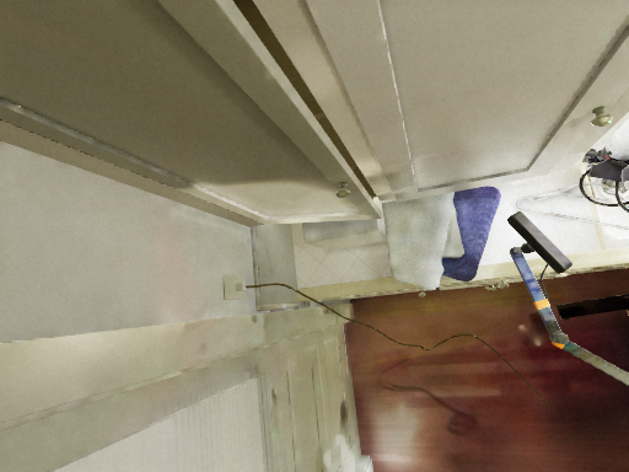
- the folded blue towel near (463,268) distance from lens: 121.3 cm.
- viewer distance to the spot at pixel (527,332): 199.6 cm.
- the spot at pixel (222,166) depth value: 66.4 cm.
